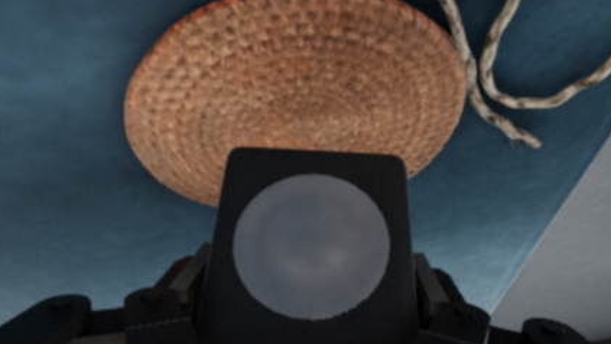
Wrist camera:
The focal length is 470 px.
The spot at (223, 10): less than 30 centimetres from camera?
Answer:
Yep.
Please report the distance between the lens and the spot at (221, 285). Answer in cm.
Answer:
It's 12.0 centimetres away.
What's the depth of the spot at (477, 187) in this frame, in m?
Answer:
Roughly 0.307 metres.
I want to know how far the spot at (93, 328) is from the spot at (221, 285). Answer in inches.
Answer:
1.2 inches or so.
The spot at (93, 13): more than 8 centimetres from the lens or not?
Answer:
Yep.
